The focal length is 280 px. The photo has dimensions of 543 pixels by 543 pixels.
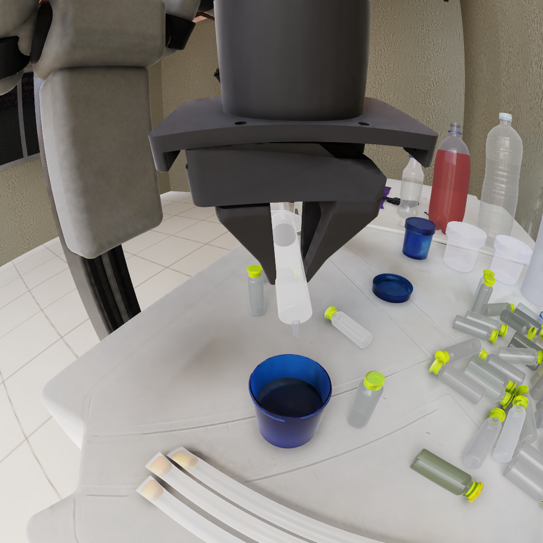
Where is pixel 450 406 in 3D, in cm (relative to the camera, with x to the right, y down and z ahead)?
(16.9, 12.7, 19.9)

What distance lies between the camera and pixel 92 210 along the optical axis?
0.319 meters

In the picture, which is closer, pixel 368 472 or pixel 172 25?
pixel 368 472

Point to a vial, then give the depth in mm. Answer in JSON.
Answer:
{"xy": [513, 467], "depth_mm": 116}

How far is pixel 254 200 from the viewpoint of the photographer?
92 millimetres

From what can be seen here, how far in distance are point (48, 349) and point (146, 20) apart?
1549 mm

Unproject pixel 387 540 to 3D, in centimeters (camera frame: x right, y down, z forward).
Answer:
(7.8, 18.0, 10.9)

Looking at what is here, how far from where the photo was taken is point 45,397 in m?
0.201

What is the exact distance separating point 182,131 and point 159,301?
0.325m

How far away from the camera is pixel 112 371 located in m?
0.247

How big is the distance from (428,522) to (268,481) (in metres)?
0.124

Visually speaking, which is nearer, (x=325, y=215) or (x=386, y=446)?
(x=325, y=215)

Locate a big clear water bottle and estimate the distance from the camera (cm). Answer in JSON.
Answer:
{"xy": [498, 163], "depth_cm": 41.7}

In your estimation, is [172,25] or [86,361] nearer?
[86,361]

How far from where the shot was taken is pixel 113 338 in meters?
0.291

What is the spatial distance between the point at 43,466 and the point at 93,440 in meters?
0.972

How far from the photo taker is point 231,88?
0.254 feet

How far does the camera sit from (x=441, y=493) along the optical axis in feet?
0.428

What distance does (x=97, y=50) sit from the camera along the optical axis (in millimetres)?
219
